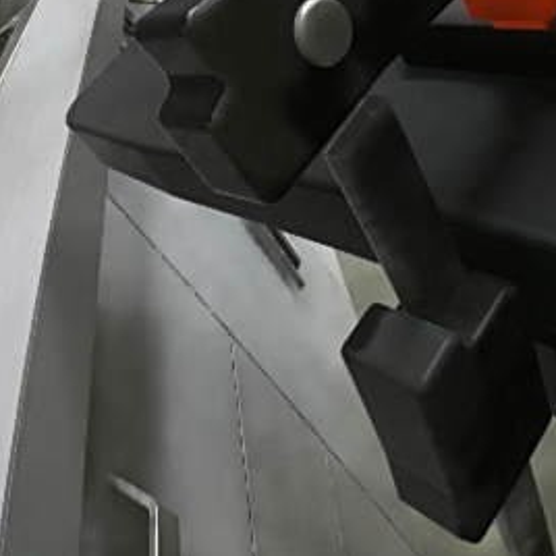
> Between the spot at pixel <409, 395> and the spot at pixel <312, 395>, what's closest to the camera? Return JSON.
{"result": "spot at pixel <409, 395>"}
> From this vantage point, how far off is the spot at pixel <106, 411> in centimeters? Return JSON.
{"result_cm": 32.6}
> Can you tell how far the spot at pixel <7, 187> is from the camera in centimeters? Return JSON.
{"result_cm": 37.7}
